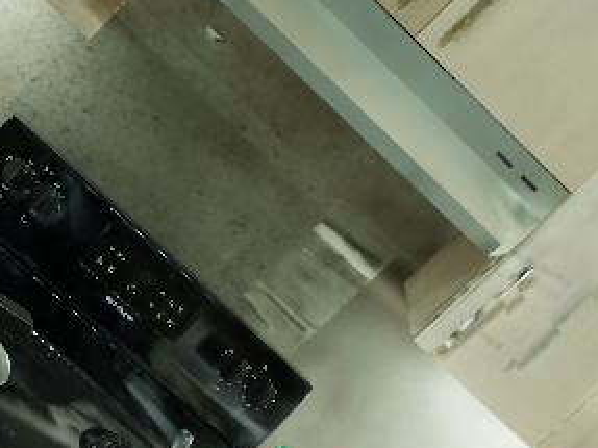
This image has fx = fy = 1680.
Q: Tell me how far into the scene the spot at (194, 407) sits, measured from the camera. (in metres)
A: 3.16 m
Q: What's the as-the-crow-flies distance from the spot at (194, 407) to the spot at (515, 23)? (in metres)
A: 0.96 m
Q: Depth reading at the spot at (123, 215)? (in metres)
A: 3.07 m
Q: What's the as-the-crow-flies distance from the spot at (190, 276) to the spot at (123, 215)? (in metres)
A: 0.17 m
Q: I want to know how far the spot at (190, 276) is from the camera. (in metres)
A: 3.11 m
Q: If I'm looking through this camera, how far away is the spot at (515, 23)? (in metres)
A: 2.75 m
Q: Determine whether the spot at (55, 117) is located at a distance greater than 2 m from the camera. Return a boolean.
A: True
Q: Please estimate how far the spot at (19, 167) lies from the spot at (55, 117). (in metres)
A: 0.16 m
